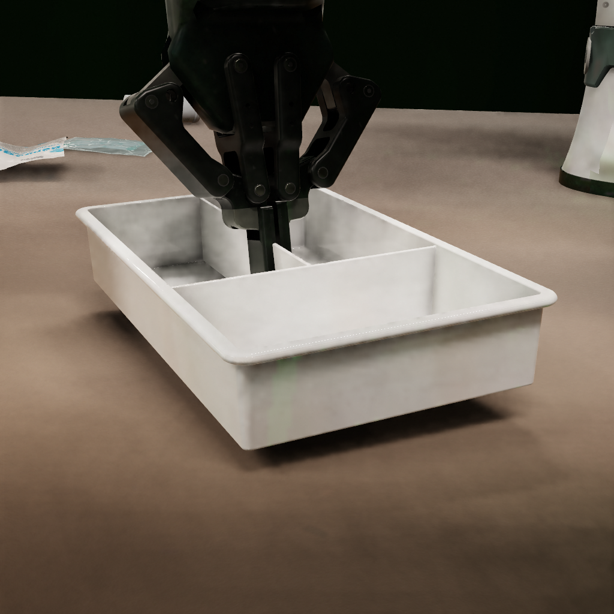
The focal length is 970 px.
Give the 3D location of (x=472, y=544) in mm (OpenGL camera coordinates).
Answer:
(53, -77, -314)

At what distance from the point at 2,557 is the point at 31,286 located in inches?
11.69

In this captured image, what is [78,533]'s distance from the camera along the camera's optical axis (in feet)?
1.028

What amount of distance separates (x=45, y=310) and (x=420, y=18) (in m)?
1.411

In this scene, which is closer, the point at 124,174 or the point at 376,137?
the point at 124,174

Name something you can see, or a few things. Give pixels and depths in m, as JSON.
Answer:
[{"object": "gauze", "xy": [143, 149], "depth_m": 1.068}]

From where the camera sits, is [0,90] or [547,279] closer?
[547,279]

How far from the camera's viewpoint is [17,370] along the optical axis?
0.447m

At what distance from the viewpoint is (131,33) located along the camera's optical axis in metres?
1.781

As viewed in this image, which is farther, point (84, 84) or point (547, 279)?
point (84, 84)

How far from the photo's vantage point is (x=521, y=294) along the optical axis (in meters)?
0.401

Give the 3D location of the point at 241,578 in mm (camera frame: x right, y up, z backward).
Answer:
(-20, -82, -292)

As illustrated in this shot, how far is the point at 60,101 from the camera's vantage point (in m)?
1.560

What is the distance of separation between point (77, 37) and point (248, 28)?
4.836 feet

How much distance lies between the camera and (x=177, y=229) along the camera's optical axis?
548mm

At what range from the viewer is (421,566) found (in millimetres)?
301

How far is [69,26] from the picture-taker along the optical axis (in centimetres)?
181.3

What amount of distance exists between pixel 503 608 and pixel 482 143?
1006 mm
